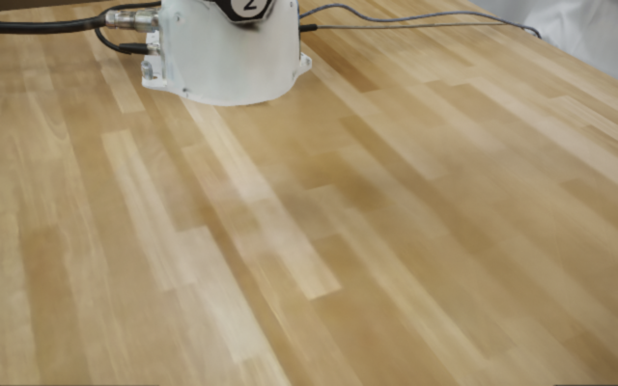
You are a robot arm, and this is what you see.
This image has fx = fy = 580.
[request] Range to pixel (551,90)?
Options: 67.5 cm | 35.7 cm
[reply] 67.5 cm
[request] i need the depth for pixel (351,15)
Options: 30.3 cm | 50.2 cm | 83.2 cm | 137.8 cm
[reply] 83.2 cm
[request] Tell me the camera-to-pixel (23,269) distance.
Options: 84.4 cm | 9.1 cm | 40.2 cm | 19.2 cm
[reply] 40.2 cm
